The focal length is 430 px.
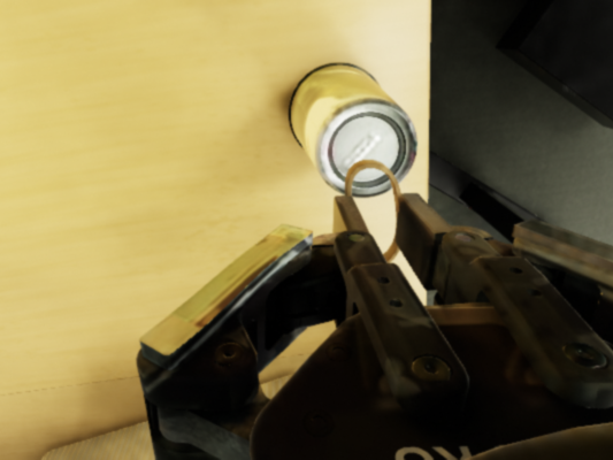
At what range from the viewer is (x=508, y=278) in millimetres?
95

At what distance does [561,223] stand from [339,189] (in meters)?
1.22

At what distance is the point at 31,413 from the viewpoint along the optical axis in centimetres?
37.6

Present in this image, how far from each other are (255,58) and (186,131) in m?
0.07

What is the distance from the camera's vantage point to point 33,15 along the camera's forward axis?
0.24 metres

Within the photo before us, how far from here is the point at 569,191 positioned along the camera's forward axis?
3.841ft

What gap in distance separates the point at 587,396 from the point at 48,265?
0.34 meters

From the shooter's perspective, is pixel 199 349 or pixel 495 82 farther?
pixel 495 82

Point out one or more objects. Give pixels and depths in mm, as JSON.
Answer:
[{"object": "brown rubber band", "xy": [352, 174], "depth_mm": 160}]

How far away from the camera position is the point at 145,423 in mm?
379

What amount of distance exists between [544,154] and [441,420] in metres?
1.22

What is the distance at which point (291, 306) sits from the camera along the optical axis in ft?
0.39

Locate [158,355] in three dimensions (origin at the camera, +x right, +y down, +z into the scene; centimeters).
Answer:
(-2.7, 2.3, 7.7)

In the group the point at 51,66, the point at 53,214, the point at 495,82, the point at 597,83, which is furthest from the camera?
the point at 495,82

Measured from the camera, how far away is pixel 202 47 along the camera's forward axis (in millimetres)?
260

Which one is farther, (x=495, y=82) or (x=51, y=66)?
(x=495, y=82)

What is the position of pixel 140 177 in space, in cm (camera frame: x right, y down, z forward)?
(-11.6, -3.6, 29.1)

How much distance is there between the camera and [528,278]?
9.5 centimetres
